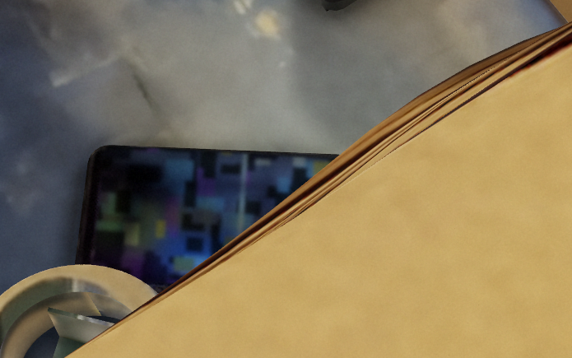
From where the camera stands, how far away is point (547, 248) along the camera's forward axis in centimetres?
98.6

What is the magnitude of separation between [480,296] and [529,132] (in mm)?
78

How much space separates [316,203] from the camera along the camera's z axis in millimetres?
1004

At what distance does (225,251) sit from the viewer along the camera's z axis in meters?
1.045

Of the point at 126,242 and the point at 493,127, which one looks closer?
the point at 493,127

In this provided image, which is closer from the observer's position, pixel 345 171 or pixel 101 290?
pixel 345 171

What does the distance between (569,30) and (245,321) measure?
19.6 cm

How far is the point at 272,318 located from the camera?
980mm

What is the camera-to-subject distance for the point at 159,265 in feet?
4.037

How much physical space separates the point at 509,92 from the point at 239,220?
260mm

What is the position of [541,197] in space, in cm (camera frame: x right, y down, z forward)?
(10.9, 0.8, 99.5)

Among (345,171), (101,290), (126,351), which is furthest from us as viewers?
(101,290)

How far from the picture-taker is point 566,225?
0.989m

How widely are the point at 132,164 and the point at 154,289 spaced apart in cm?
7.2

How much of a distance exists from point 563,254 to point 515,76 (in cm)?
8.5

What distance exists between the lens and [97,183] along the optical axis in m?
1.251

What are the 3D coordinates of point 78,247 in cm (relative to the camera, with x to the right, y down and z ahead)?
(-11.0, 3.6, 123.8)

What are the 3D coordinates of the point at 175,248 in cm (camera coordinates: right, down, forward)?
(-5.8, 3.7, 123.4)

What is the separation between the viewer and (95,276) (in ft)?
3.905

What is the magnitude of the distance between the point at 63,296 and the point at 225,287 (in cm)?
22.5

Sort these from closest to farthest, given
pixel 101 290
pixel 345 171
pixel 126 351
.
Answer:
pixel 126 351, pixel 345 171, pixel 101 290

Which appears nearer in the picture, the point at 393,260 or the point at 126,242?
the point at 393,260

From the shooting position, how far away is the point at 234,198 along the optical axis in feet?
4.075
